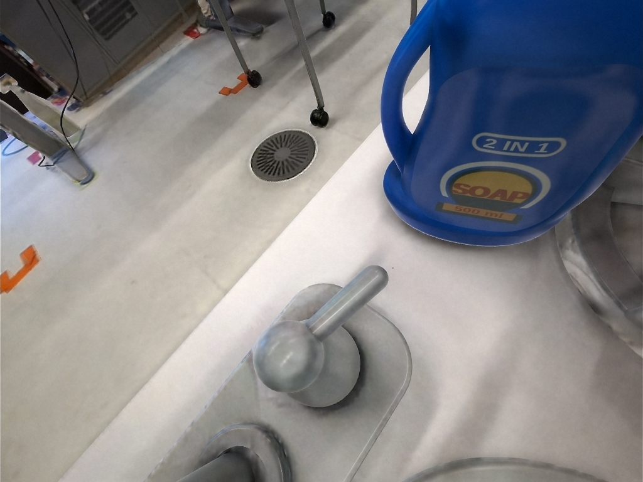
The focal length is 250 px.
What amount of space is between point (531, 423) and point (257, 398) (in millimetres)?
100

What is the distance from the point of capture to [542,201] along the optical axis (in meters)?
0.082

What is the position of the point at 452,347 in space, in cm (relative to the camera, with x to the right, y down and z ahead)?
(5.5, 4.5, 10.5)

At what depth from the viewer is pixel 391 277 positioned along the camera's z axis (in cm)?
12.4

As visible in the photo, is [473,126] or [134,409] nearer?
[473,126]

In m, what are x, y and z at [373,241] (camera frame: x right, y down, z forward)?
(0.028, 0.000, 0.135)

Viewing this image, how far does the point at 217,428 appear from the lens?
0.094 meters

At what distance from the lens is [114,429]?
121 mm

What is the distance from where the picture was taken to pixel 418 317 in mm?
113

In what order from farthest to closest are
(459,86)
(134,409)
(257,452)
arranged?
(134,409), (257,452), (459,86)

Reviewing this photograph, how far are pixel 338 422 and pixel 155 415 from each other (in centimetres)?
9.3

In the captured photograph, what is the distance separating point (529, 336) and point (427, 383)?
45 mm

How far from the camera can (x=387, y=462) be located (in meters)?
0.093

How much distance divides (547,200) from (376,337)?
0.075 metres

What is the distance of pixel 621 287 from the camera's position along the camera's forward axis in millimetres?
92

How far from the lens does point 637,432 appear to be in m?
0.083

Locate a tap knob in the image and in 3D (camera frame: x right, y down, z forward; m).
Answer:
(289, 358), at (-0.007, 0.025, 0.053)
